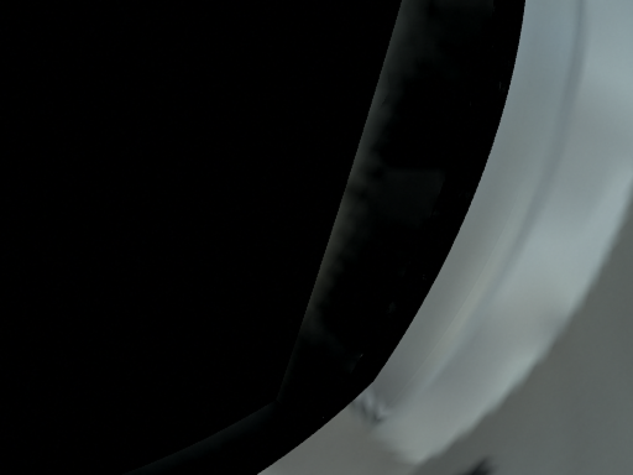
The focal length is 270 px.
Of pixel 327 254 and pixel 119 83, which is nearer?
pixel 119 83

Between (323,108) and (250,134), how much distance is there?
0.396 feet

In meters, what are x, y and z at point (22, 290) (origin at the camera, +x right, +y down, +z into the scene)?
(-0.301, 0.054, 0.159)

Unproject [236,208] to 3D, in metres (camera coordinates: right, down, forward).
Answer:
(-0.101, -0.037, 0.335)

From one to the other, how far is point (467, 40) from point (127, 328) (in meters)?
0.623

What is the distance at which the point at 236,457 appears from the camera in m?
0.548

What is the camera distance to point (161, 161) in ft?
0.772

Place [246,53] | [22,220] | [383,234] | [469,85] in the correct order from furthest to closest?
[383,234] > [469,85] > [246,53] > [22,220]

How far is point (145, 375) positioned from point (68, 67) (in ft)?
1.372

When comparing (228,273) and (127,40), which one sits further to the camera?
(228,273)

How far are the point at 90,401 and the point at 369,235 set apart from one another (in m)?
0.545

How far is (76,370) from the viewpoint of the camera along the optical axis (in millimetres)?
235

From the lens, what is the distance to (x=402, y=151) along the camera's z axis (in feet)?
1.309

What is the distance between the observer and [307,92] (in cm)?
32.1

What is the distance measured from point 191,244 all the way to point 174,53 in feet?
0.706

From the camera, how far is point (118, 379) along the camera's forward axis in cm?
29.5

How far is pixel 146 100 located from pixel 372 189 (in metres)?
0.358

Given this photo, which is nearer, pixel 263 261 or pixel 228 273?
pixel 228 273

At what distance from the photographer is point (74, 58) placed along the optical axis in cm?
12.5

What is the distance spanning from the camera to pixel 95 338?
9.79 inches

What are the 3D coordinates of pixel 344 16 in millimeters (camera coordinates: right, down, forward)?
(38, -303, 289)

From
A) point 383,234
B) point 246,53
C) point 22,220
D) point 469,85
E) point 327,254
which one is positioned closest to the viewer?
point 22,220

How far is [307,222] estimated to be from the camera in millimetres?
453
